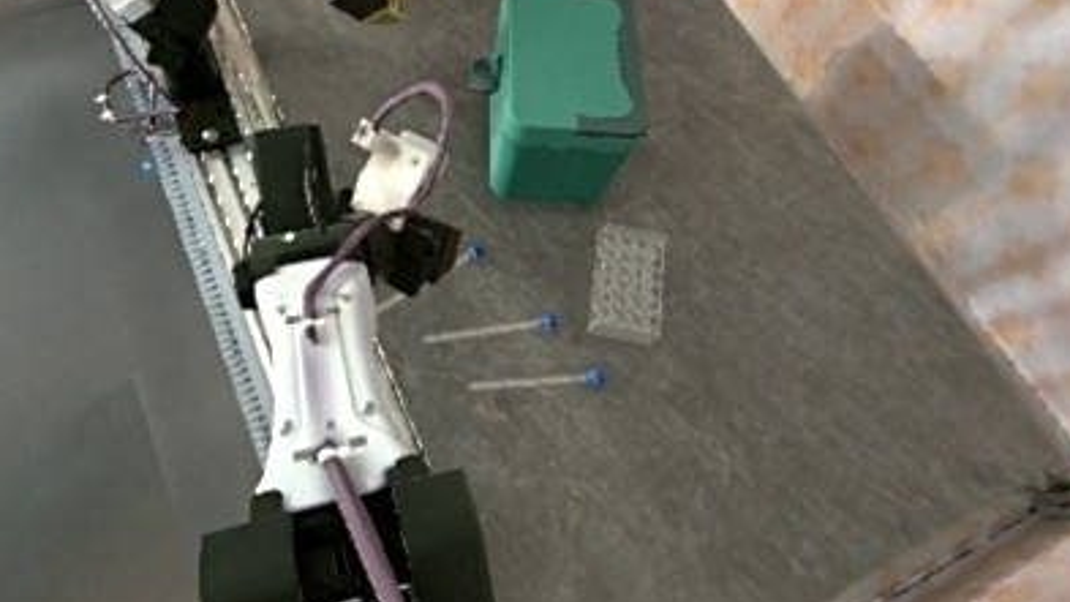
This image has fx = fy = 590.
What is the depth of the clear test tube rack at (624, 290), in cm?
72.6
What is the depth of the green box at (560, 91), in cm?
65.2
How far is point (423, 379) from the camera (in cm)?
66.4
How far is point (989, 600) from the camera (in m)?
0.625
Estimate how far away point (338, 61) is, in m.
0.807
